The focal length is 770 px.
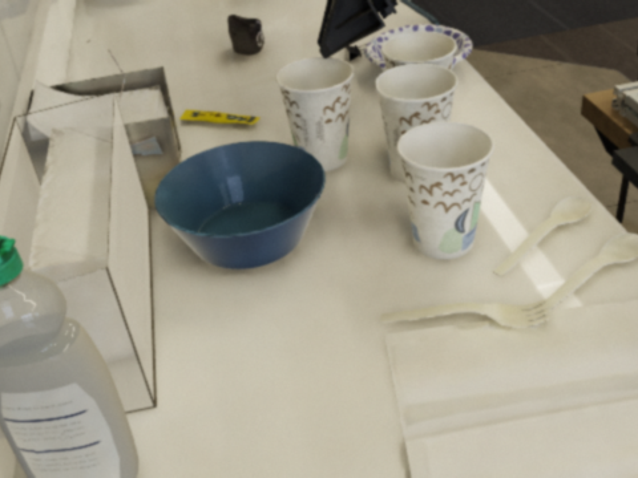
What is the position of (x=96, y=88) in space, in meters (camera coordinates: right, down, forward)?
(-0.272, -0.185, 0.928)

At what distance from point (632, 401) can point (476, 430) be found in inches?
4.80

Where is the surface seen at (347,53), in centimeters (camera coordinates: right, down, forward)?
(4.3, -28.0, 116.0)

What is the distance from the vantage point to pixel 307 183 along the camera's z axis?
818 millimetres

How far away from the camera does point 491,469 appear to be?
22.04 inches

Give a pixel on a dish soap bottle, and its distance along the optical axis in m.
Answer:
[21,328], 0.462 m

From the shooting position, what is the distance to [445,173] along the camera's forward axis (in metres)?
0.688

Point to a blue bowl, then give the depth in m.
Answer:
(227, 185), 0.857 m

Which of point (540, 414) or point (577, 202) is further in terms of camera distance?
point (577, 202)

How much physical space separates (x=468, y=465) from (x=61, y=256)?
1.170ft

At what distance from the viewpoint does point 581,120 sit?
2650 millimetres

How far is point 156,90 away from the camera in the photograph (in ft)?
3.018

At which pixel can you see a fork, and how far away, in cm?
[493, 311], 68.6 cm

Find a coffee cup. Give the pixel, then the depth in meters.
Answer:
(319,121), 0.862 meters

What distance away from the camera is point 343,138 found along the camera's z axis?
0.895 m

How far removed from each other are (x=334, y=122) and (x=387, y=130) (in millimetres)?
64

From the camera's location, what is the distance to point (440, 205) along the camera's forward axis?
2.344 feet

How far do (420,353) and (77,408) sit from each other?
0.293 metres

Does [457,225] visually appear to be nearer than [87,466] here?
No

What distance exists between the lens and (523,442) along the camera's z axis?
1.882 feet

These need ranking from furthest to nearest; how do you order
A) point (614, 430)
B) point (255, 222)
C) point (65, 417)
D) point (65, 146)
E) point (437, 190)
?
point (255, 222)
point (65, 146)
point (437, 190)
point (614, 430)
point (65, 417)
